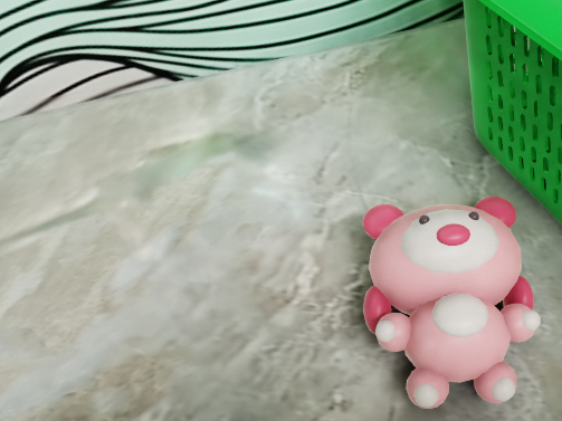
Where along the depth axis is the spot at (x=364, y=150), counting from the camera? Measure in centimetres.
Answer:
26.6 centimetres
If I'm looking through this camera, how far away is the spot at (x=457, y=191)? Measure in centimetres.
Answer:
23.7 centimetres
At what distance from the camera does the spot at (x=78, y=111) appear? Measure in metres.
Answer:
0.321 metres
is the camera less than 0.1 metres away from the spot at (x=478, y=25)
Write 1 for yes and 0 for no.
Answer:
0
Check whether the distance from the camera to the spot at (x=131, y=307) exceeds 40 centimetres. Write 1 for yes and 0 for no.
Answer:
0
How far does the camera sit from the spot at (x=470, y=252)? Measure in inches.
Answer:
6.4 inches
